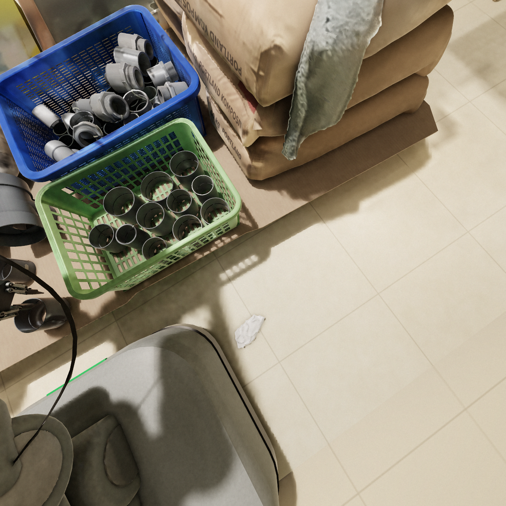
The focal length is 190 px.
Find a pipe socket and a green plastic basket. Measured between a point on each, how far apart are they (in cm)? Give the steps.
Pipe socket: at (193, 208), depth ≈ 57.6 cm
Green plastic basket: at (42, 204), depth ≈ 48.4 cm
Offset across the image ≈ 35.7 cm
Depth offset = 57.6 - 48.4 = 9.2 cm
Distance = √(offset across the image² + depth offset²) = √(35.7² + 9.2²) = 36.9 cm
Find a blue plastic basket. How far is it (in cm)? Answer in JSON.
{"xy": [63, 52], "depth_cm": 56.0}
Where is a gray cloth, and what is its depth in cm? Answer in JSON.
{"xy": [328, 75], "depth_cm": 32.0}
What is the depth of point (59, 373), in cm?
67.5
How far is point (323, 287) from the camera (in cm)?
70.4
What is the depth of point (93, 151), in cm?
48.4
